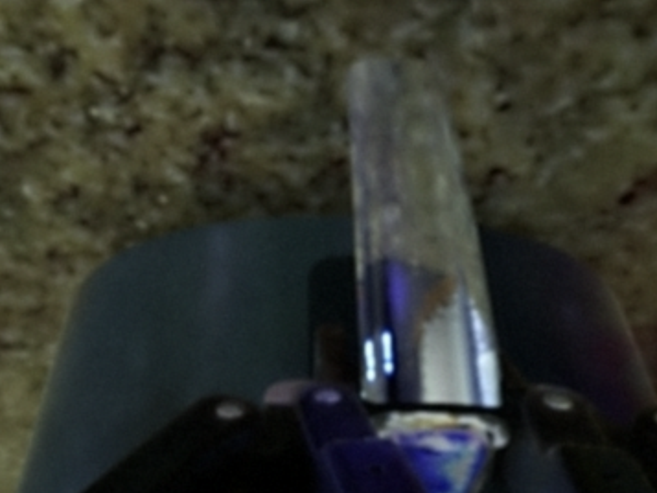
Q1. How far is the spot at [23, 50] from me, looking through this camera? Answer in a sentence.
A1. In camera coordinates, the spot at [23, 50] has a depth of 242 millimetres.

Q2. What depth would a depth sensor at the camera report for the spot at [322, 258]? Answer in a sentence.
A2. The spot at [322, 258] has a depth from the camera of 251 millimetres.

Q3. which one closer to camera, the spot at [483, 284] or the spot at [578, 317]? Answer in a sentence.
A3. Between the spot at [578, 317] and the spot at [483, 284], the nearer to the camera turns out to be the spot at [483, 284].

